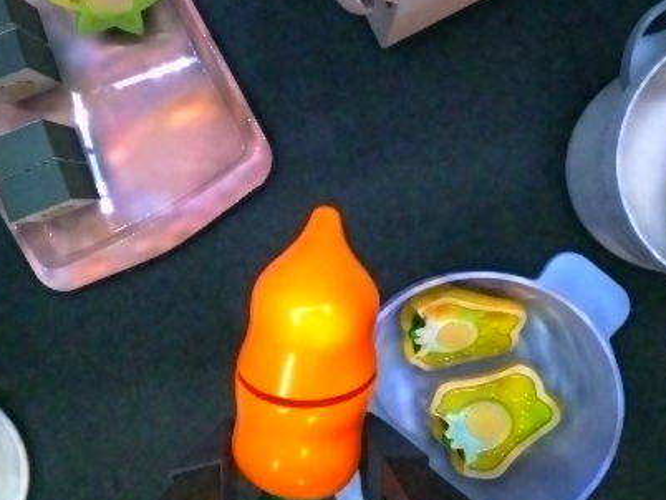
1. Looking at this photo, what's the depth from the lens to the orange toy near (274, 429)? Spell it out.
One hundred twenty-six millimetres.
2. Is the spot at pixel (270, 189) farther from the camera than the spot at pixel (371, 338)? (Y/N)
Y.
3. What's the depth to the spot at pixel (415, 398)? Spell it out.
Two hundred ninety-four millimetres.
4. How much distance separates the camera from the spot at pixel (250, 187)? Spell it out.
Two hundred sixty-nine millimetres.
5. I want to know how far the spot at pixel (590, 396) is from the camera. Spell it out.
Two hundred sixty-one millimetres.
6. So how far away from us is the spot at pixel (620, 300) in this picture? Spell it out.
Two hundred forty millimetres.
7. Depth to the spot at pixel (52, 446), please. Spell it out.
Two hundred ninety-two millimetres.
